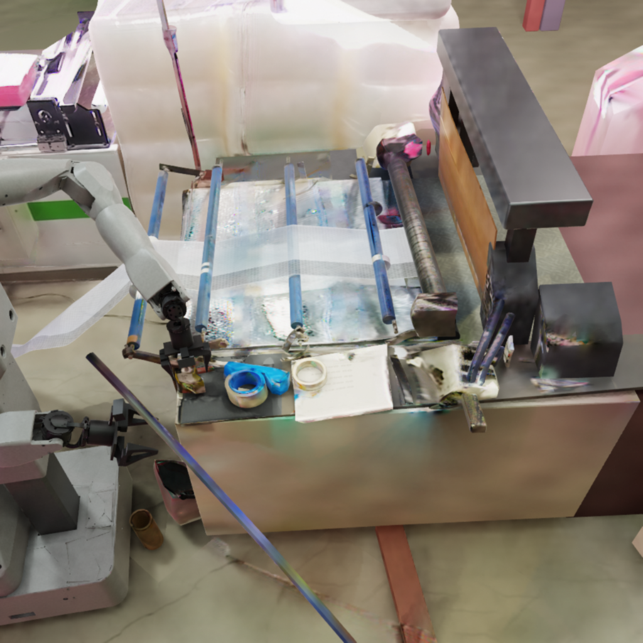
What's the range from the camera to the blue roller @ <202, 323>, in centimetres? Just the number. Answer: 186
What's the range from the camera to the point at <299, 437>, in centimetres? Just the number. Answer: 183
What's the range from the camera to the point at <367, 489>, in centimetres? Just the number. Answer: 206
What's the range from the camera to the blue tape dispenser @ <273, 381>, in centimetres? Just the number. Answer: 177
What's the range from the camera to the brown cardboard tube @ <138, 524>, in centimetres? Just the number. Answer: 229
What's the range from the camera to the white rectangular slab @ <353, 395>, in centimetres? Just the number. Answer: 178
